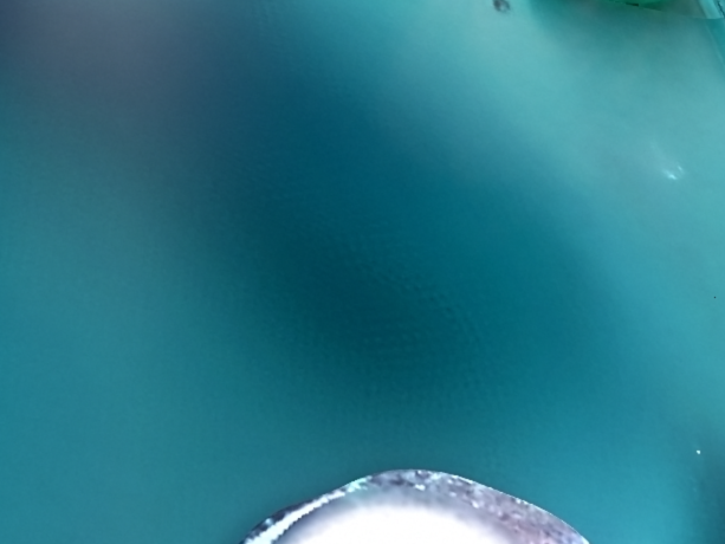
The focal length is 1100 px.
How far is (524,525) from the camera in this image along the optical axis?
172 millimetres

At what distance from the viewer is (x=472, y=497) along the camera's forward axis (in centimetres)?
17.3

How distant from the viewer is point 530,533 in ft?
0.562

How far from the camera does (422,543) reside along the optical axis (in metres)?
0.164

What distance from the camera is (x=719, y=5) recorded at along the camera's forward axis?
1.020ft

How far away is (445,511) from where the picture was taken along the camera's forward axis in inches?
6.68

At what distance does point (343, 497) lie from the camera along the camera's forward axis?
0.166 meters

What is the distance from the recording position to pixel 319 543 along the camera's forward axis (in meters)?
0.159

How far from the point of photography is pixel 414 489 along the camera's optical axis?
0.171 metres

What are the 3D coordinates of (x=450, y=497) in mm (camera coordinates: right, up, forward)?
(14, -36, 172)

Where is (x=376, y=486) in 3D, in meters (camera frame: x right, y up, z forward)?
(0.002, -0.033, 0.169)

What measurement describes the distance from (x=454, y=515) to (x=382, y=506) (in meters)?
0.012

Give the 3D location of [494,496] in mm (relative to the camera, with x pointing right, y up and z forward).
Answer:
(21, -36, 174)
